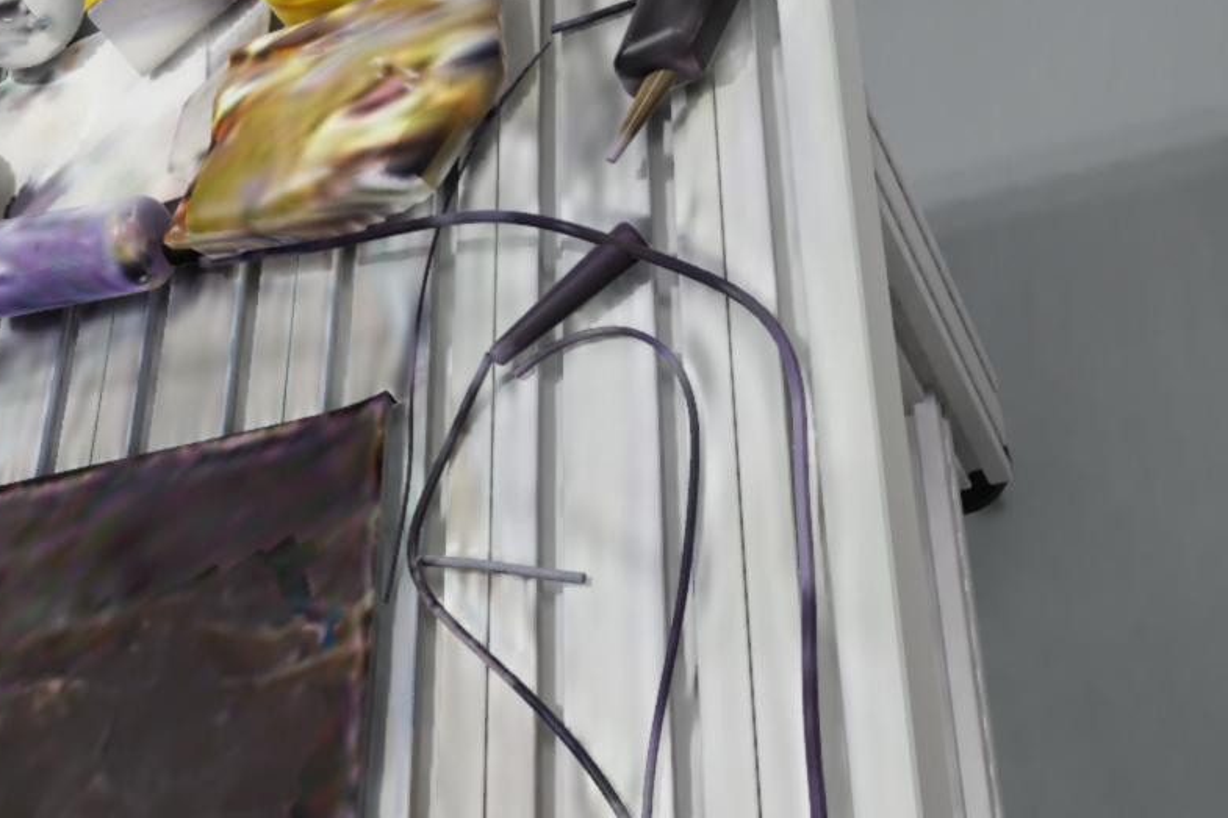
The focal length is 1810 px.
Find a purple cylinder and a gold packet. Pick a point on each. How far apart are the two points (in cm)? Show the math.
Purple cylinder: at (122, 235), depth ≈ 72.9 cm
Gold packet: at (269, 160), depth ≈ 70.3 cm
Gap in the image plane ≈ 6.8 cm
Depth gap = 72.9 - 70.3 = 2.6 cm
Straight-line distance = sqrt(gap in the image plane^2 + depth gap^2) = sqrt(6.8^2 + 2.6^2) = 7.3 cm
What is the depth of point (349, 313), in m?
0.712
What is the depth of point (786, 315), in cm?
61.8
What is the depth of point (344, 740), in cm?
59.3
